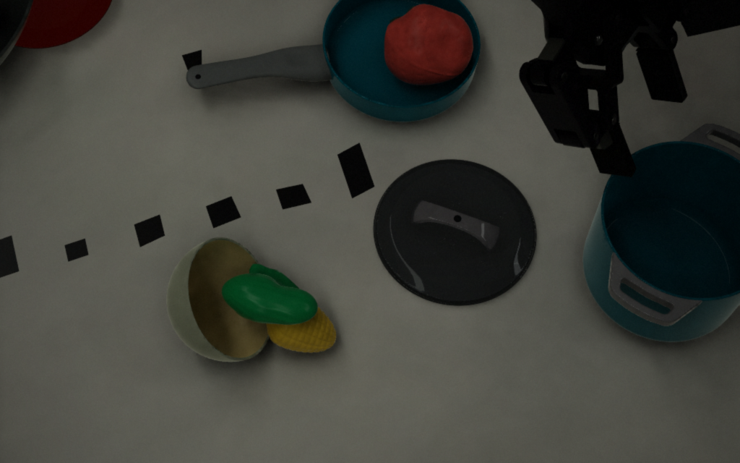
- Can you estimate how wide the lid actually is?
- Approx. 11.2 cm
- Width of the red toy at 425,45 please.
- Approx. 6.3 cm
